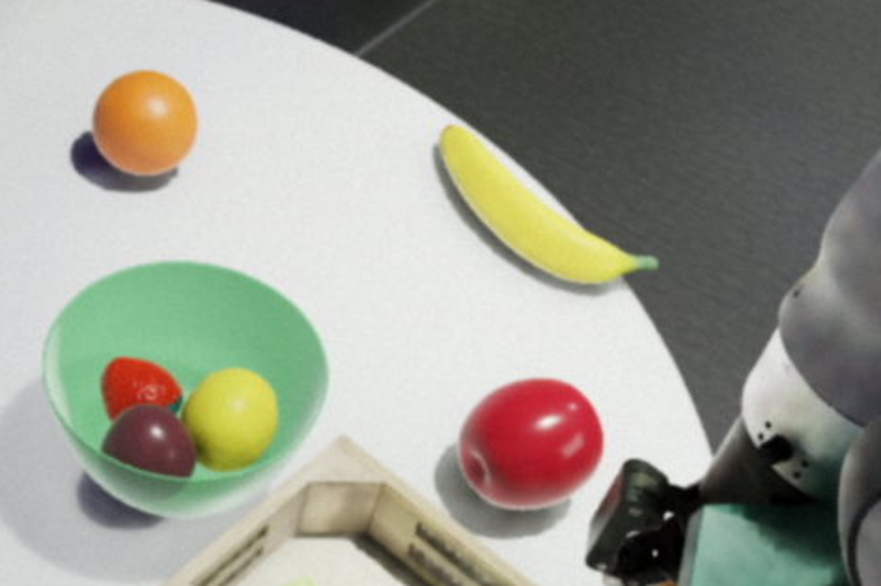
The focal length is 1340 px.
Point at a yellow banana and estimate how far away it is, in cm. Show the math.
Position in the image: (553, 251)
Opposite edges: (442, 158), (615, 276)
Size in pixels = √((615 − 442)² + (276 − 158)²) = 209 px
Physical size ≈ 15.1 cm
Distance from the camera = focal length × physical size ÷ size in pixels = 1340 × 15.1 ÷ 209 = 96.8 cm
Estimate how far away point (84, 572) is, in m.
0.714
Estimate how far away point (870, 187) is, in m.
0.480
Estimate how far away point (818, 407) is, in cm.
51.7
